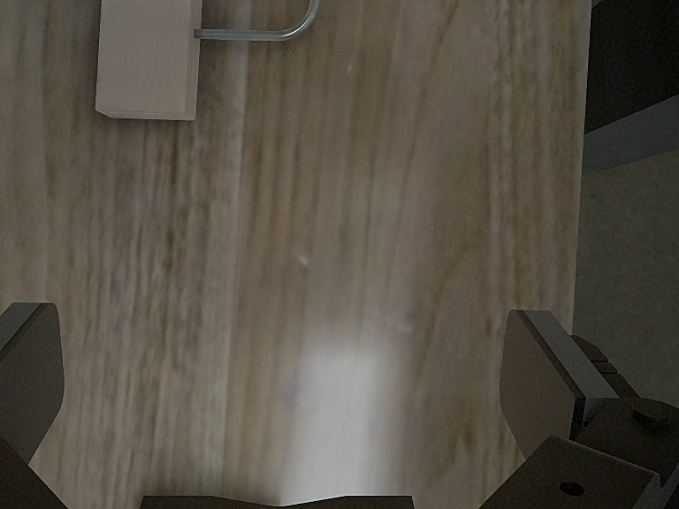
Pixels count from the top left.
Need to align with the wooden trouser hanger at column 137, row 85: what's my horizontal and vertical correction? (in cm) left by 4.4, up by 4.1
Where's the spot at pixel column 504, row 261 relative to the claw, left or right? right
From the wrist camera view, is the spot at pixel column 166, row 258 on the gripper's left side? yes
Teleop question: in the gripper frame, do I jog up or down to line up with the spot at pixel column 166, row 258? down
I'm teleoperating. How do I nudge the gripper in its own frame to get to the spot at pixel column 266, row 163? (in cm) left by 0.8, up by 1.6, forward by 9.6
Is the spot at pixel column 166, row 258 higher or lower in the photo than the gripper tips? higher
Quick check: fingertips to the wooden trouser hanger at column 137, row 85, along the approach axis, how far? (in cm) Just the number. 8.8
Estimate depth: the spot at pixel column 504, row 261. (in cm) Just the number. 24.3
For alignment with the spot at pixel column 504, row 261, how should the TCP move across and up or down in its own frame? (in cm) right by 6.7, down by 1.4
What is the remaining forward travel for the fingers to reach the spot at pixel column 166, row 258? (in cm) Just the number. 8.6
